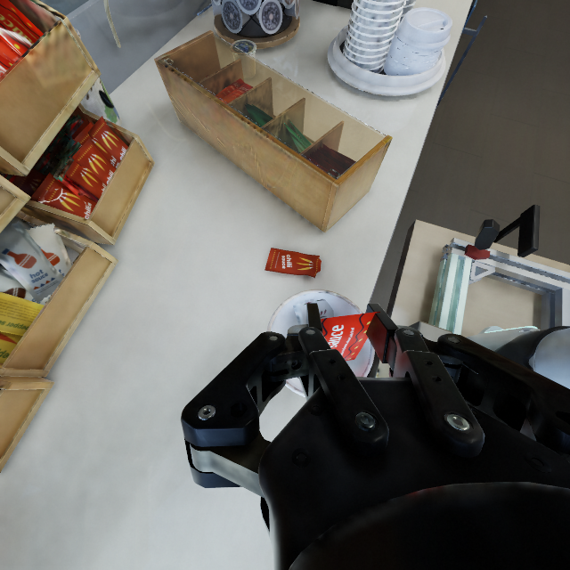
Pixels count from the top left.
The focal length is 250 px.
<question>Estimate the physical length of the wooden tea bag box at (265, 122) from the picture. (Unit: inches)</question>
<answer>14.6 inches</answer>
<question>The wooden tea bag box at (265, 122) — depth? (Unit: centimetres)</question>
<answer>32.0 centimetres</answer>
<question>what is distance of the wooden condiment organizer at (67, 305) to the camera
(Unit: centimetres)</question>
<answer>29.6 centimetres</answer>
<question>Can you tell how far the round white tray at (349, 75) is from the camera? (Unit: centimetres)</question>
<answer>48.2 centimetres</answer>
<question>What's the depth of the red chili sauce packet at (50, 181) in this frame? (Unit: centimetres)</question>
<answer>30.6 centimetres</answer>
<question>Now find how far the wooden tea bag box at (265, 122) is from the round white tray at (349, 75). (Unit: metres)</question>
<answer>0.299 metres</answer>
